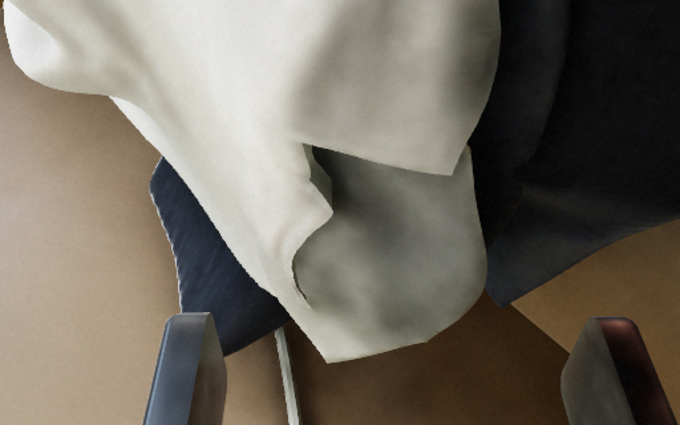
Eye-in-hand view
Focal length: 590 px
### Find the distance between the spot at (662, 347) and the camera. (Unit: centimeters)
22.6cm

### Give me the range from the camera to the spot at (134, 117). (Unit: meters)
0.251m

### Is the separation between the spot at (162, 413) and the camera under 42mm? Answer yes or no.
no

